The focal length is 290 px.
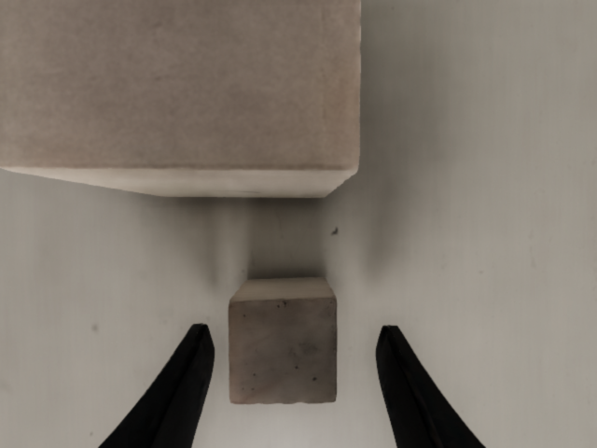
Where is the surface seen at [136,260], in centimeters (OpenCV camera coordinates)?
(-8.0, 1.8, 14.2)

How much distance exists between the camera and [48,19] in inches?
2.43

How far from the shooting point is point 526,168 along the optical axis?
5.72 inches

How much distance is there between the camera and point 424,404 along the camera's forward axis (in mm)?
85

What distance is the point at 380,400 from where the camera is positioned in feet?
0.479

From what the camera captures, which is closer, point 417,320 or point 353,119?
point 353,119

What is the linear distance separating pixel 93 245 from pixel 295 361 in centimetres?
11.3

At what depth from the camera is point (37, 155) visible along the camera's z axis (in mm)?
62

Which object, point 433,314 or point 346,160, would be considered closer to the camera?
point 346,160

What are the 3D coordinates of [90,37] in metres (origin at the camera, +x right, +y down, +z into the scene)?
(-0.045, -0.040, 0.062)

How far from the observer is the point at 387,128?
0.144 m

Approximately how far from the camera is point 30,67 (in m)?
0.062

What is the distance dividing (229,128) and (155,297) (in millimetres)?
114

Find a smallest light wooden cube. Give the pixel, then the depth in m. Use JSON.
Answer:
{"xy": [273, 363], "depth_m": 0.105}

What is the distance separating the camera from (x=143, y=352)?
0.470 ft

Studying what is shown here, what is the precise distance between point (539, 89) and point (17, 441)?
314mm

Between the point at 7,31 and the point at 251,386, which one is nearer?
the point at 7,31
